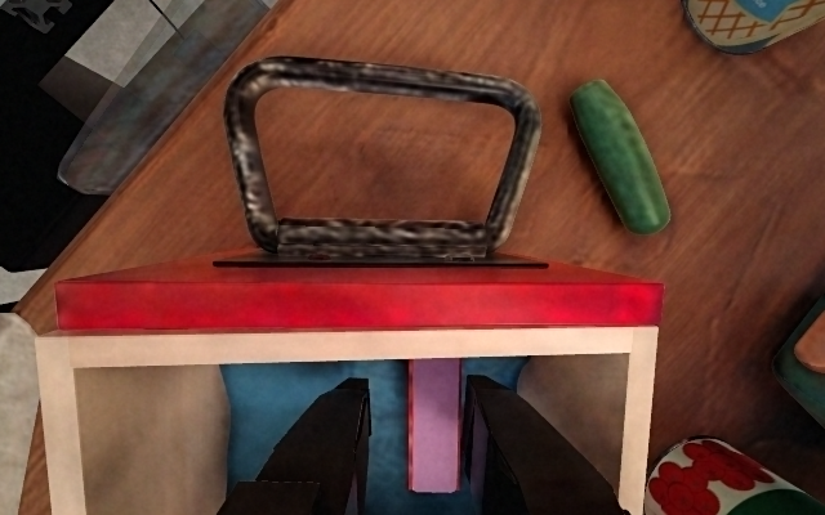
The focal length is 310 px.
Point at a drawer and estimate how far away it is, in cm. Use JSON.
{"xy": [106, 456], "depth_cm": 5.9}
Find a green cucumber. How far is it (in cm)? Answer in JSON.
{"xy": [605, 143], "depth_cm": 13.1}
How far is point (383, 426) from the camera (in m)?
0.107
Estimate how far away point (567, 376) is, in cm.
8.4
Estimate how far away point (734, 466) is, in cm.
14.8
